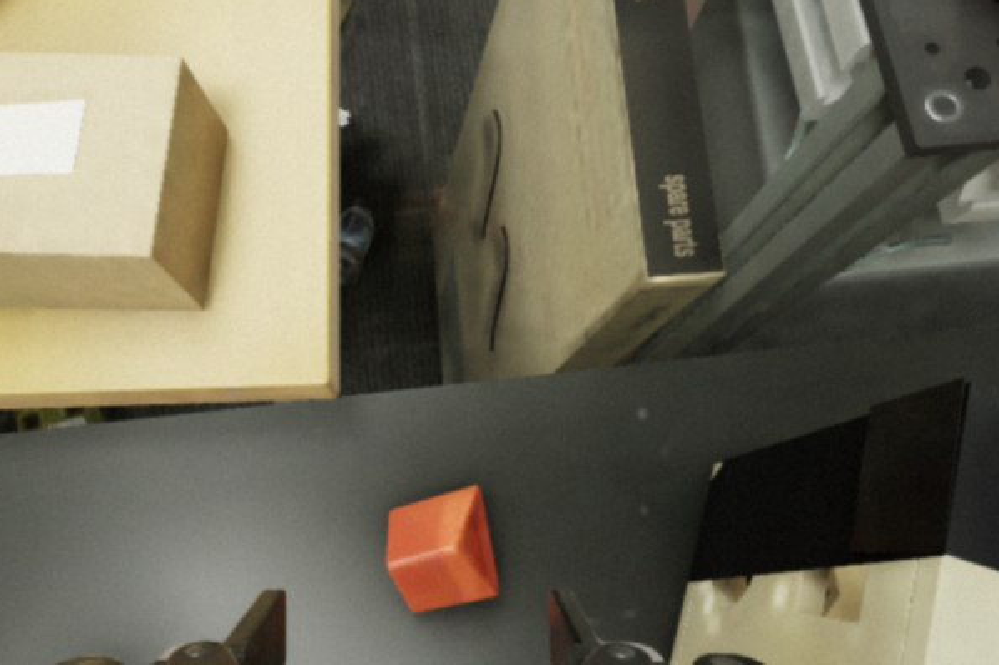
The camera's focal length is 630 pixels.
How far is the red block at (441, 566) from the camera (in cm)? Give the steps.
Physical span ~ 4.4 cm
Edges: (428, 499), (449, 604)
Span in pixels = sqrt((449 - 428)**2 + (604 - 499)**2) = 107 px
Distance = focal length * physical span / span in pixels = 630 * 4.4 / 107 = 25.9 cm
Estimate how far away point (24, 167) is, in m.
0.238
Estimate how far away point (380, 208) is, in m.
1.104
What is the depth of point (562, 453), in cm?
28.4
